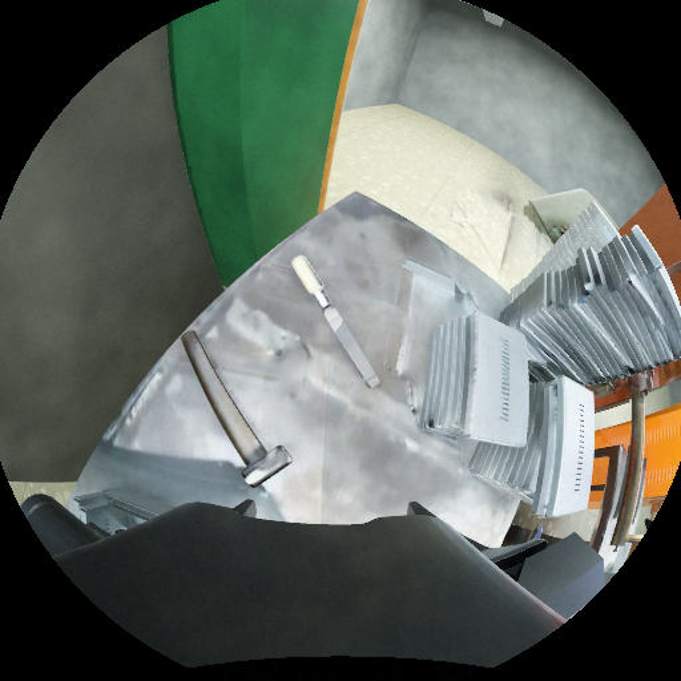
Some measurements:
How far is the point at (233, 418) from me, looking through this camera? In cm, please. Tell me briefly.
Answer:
The depth is 27.4 cm.
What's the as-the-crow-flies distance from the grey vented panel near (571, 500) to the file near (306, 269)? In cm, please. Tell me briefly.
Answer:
Just about 49.5 cm.
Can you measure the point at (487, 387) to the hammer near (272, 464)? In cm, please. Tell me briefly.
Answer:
Close to 27.0 cm.
